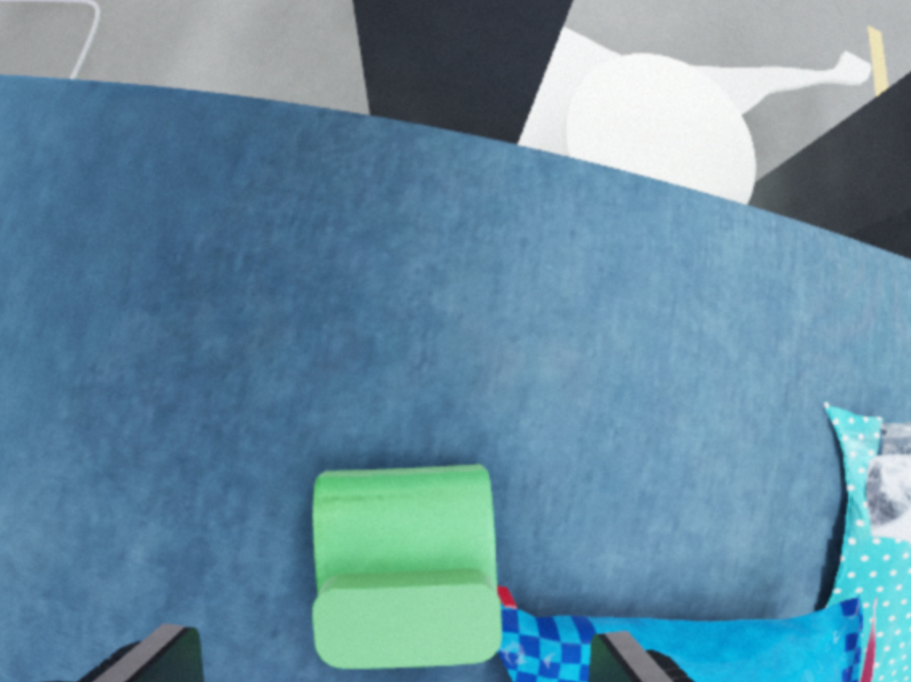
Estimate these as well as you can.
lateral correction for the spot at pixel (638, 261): right
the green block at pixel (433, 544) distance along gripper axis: 8.4 cm
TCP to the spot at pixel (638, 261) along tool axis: 12.2 cm
